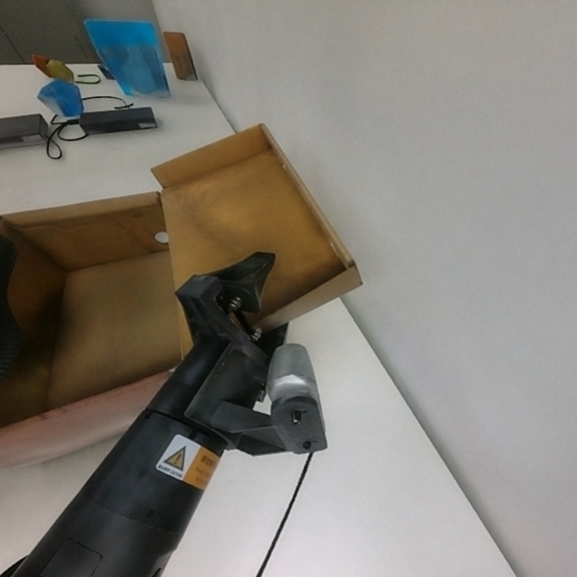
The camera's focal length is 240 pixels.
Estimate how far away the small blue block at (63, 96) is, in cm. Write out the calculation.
True size ≈ 10.9 cm
Edges: (55, 114), (70, 83)
Size in the image = √((70 - 55)² + (114 - 83)²) = 34 px
Depth = focal length · true size / size in the image = 240 · 10.9 / 34 = 76.9 cm
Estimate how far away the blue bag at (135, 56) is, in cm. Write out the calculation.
True size ≈ 19.6 cm
Edges: (105, 64), (160, 50)
Size in the image = √((160 - 105)² + (64 - 50)²) = 57 px
Depth = focal length · true size / size in the image = 240 · 19.6 / 57 = 82.5 cm
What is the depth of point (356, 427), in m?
0.335
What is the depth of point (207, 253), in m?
0.309
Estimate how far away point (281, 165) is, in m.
0.388
